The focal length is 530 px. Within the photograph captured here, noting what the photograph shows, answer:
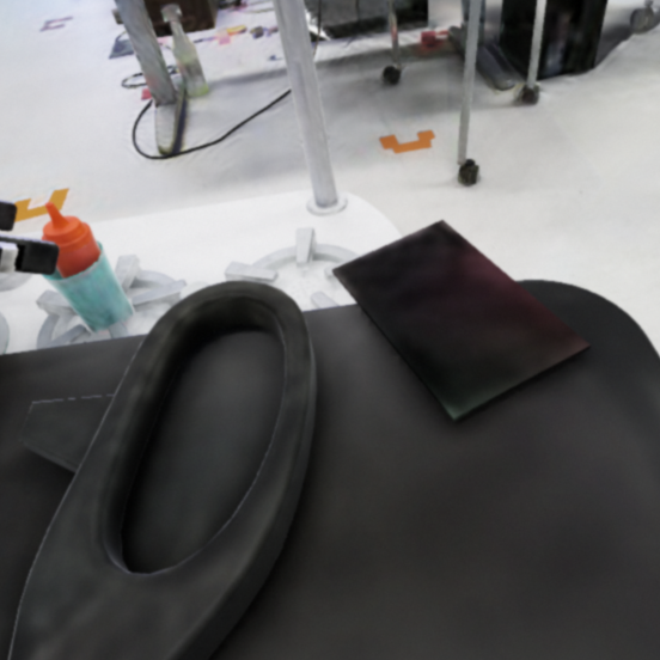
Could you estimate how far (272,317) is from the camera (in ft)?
0.299

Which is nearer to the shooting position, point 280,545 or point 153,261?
point 280,545

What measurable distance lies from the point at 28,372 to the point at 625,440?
102mm

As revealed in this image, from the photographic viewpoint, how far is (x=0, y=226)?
1.358 ft

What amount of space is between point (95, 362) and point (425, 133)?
158.6cm

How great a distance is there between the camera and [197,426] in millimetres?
86

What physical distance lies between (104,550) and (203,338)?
43 millimetres

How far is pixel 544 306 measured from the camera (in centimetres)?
9.0

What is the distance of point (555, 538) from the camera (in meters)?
0.066

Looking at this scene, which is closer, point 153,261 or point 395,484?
point 395,484

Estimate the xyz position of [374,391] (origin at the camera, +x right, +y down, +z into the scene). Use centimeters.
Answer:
(0.7, 1.0, 8.6)

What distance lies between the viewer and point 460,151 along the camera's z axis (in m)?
1.272

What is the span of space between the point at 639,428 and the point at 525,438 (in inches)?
0.65

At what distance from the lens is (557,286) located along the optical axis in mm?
96

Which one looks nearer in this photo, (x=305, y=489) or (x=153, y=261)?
(x=305, y=489)

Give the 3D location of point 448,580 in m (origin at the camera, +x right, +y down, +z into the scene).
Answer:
(0.015, 0.032, 0.065)

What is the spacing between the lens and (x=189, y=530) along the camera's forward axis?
0.074m
